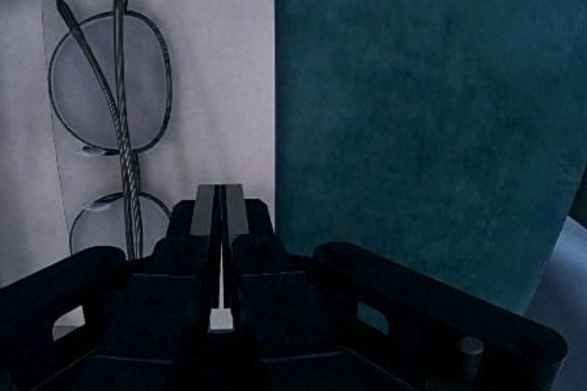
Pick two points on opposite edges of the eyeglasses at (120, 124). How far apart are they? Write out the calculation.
True size ≈ 3.9 cm
Edge pixels: (62, 124), (167, 124)
Size in pixels = 167 - 62 = 105 px
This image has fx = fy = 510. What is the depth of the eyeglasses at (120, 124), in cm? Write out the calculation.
Depth = focal length × true size / size in pixels = 510 × 3.9 / 105 = 18.9 cm
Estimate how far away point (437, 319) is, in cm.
8.3
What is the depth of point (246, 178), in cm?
19.1
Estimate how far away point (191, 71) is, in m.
0.178
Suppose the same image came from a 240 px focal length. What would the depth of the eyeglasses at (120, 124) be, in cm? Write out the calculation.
Depth = focal length × true size / size in pixels = 240 × 3.9 / 105 = 8.9 cm
